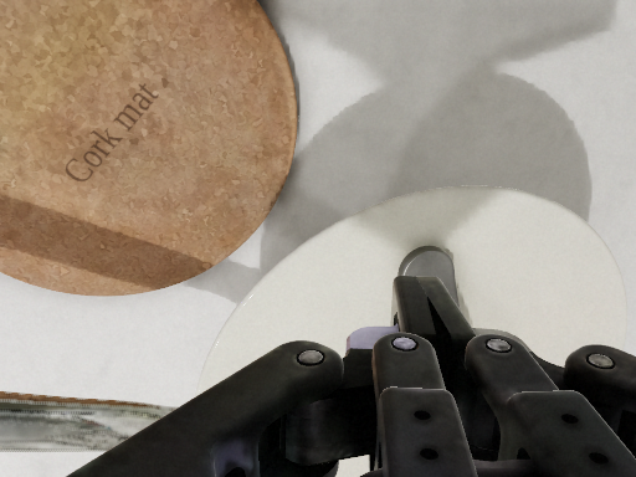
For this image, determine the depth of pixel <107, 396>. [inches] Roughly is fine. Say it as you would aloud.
Fourteen inches.
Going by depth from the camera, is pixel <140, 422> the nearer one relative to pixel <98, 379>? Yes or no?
Yes.
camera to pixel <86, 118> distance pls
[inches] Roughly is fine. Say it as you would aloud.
Eleven inches.
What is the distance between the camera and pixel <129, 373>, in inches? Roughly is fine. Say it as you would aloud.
Fourteen inches.
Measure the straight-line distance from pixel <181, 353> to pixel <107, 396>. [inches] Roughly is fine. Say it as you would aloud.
Two inches.
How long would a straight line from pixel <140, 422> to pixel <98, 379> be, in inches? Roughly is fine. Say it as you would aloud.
Five inches.
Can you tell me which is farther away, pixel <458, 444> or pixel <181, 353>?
Pixel <181, 353>.
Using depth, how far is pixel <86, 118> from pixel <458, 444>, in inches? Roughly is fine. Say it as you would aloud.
Ten inches.
